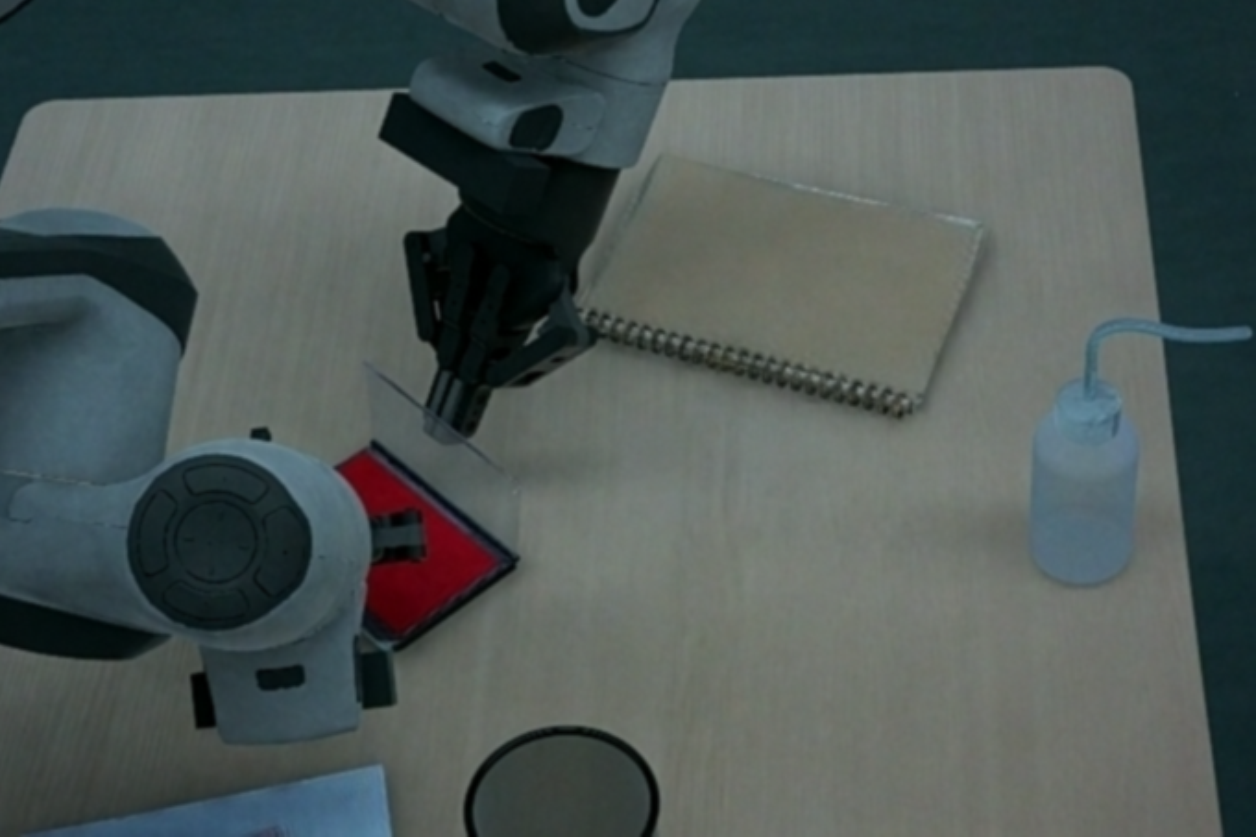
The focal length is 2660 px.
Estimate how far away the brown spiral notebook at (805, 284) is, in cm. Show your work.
Actual span ≈ 20.8 cm
Opposite edges: (615, 233), (950, 323)
Apparent span = sqrt((950 - 615)^2 + (323 - 233)^2) = 347 px
Depth = focal length * actual span / apparent span = 2660 * 20.8 / 347 = 159.4 cm
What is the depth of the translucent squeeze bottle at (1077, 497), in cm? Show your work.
Actual span ≈ 5.1 cm
Opposite edges: (1031, 495), (1135, 501)
Apparent span = sqrt((1135 - 1031)^2 + (501 - 495)^2) = 104 px
Depth = focal length * actual span / apparent span = 2660 * 5.1 / 104 = 130.4 cm
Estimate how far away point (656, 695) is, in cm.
132.3
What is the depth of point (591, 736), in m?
1.184
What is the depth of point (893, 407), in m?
1.451
